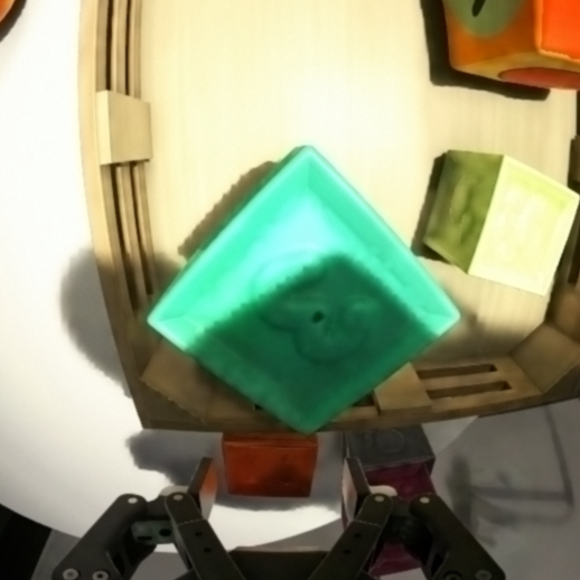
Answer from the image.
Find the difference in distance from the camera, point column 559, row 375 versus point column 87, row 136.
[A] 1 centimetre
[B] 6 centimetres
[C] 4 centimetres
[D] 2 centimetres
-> B
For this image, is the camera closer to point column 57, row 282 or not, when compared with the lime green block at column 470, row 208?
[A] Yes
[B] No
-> B
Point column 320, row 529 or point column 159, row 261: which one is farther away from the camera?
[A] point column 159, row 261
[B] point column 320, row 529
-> B
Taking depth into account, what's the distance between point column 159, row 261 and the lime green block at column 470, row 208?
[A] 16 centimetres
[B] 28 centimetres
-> A
